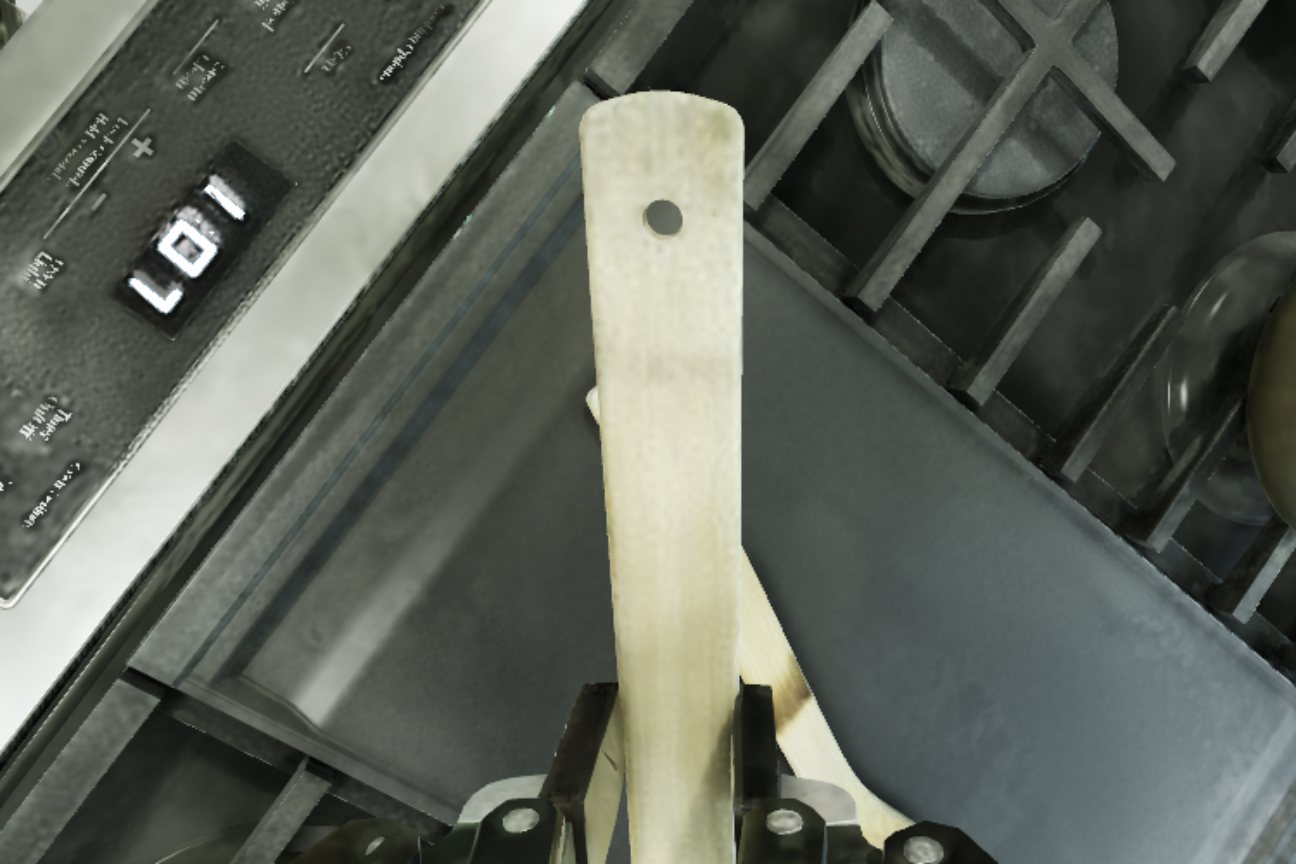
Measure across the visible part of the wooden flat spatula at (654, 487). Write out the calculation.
True size ~ 2.3 cm
Endpoints: (605, 487), (740, 487)
Size in pixels = 740 - 605 = 135 px
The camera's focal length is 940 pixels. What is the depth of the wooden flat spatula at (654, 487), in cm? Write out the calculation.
Depth = focal length * true size / size in pixels = 940 * 2.3 / 135 = 16.0 cm
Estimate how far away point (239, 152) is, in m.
0.307
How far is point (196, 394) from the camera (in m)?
0.305
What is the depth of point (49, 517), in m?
0.299
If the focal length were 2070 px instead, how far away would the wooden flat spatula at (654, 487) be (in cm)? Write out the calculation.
Depth = focal length * true size / size in pixels = 2070 * 2.3 / 135 = 35.3 cm
